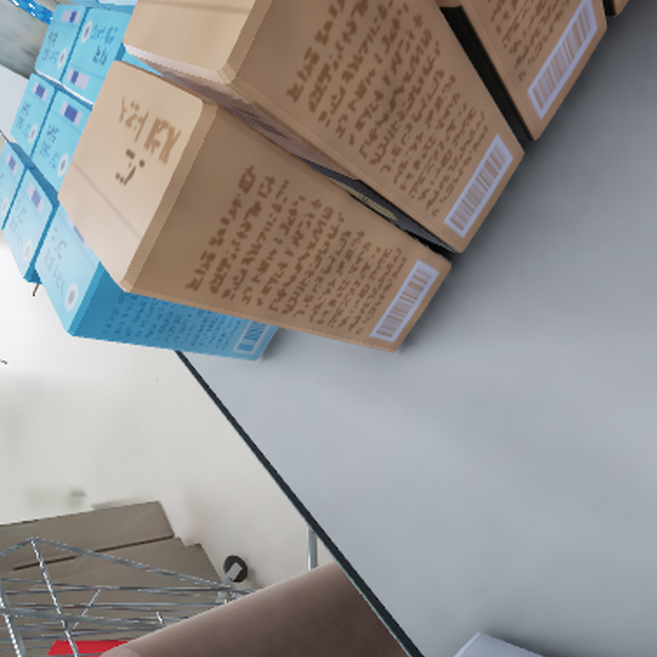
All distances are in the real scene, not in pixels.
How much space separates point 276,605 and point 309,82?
470mm

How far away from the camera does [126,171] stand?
0.08m

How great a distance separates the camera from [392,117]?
9.8cm

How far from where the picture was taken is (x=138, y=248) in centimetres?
7.7

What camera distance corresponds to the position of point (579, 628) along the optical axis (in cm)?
12.2

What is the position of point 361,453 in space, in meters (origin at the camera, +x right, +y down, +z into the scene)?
(0.011, 0.046, 0.165)

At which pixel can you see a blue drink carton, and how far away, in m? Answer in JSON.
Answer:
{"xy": [67, 25], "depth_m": 0.188}

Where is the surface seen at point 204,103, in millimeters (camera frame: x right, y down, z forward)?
(-21, -38, 71)

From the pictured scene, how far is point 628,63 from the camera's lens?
133mm

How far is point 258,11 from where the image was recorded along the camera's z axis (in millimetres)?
67

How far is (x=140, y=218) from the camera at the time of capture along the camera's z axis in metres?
0.08

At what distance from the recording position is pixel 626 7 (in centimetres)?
13.5

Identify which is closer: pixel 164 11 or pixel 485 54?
pixel 164 11

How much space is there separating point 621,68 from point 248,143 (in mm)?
122

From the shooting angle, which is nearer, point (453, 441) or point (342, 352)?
point (453, 441)

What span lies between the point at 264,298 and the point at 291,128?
38 millimetres

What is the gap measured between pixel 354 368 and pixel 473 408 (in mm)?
46

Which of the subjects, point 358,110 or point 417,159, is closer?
point 358,110
